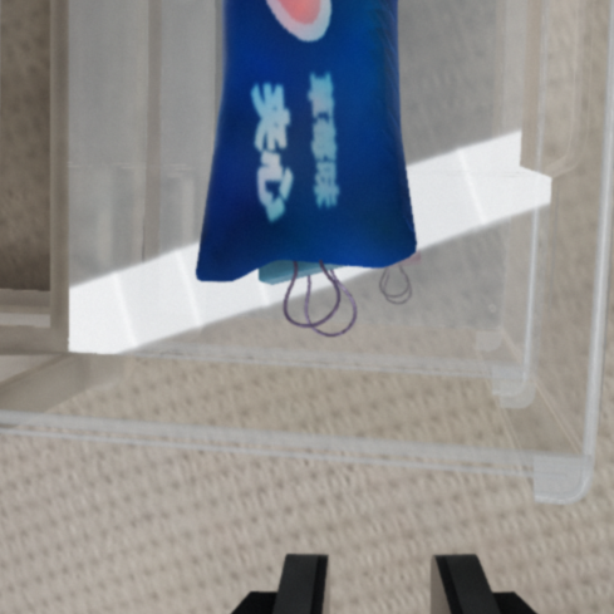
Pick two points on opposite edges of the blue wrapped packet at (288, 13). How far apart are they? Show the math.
True size ≈ 4.6 cm
Opposite edges: (222, 12), (397, 15)
Size in the image = √((397 − 222)² + (15 − 12)²) = 175 px
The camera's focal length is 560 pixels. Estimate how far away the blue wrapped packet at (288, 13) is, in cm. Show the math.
Distance from the camera = focal length × true size ÷ size in the image = 560 × 4.6 ÷ 175 = 14.7 cm
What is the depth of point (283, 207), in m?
0.143
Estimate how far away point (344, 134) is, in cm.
13.8
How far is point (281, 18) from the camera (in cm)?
13.7
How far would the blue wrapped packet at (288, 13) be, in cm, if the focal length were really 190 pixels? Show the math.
Distance from the camera = focal length × true size ÷ size in the image = 190 × 4.6 ÷ 175 = 5.0 cm
